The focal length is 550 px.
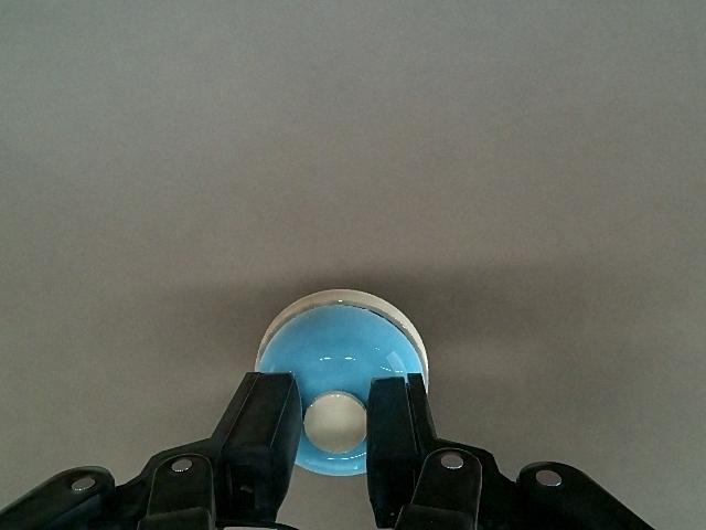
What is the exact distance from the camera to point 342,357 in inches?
6.83

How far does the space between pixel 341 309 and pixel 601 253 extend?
127 millimetres

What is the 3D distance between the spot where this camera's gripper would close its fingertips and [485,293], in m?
0.101

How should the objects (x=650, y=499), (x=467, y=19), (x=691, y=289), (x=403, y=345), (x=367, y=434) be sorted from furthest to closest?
(x=650, y=499), (x=691, y=289), (x=467, y=19), (x=403, y=345), (x=367, y=434)

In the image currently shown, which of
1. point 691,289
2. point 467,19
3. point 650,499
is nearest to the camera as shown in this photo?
point 467,19

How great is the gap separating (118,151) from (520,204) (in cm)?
17.5

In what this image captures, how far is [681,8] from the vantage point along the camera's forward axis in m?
0.220

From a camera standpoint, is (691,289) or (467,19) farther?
(691,289)

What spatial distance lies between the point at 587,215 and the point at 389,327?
11.1cm

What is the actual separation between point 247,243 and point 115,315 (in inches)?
2.77

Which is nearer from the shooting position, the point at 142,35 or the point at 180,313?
the point at 142,35

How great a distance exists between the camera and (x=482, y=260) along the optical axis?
24.2 cm

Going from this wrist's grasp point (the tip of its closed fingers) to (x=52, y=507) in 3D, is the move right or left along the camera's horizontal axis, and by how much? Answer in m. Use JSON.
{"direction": "left", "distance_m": 0.051}

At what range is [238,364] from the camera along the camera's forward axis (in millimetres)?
253

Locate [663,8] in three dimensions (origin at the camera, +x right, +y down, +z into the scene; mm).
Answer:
(125, -103, 220)

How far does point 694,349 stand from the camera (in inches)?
9.75

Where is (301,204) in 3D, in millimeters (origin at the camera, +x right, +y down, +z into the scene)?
(-22, -26, 238)

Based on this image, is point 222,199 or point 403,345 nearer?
point 403,345

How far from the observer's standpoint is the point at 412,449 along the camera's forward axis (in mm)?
127

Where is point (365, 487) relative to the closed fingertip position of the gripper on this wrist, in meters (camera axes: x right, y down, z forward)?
(0.011, 0.064, 0.090)

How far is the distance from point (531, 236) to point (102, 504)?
193 mm

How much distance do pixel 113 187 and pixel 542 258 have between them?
0.627 ft

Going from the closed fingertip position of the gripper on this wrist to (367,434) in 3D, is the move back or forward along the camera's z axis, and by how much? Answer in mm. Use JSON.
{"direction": "back", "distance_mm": 32}

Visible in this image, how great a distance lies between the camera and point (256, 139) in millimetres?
233

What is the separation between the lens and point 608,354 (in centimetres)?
24.9

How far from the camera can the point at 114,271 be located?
24.5 centimetres

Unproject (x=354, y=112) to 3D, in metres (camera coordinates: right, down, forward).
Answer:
(0.001, -0.064, 0.230)
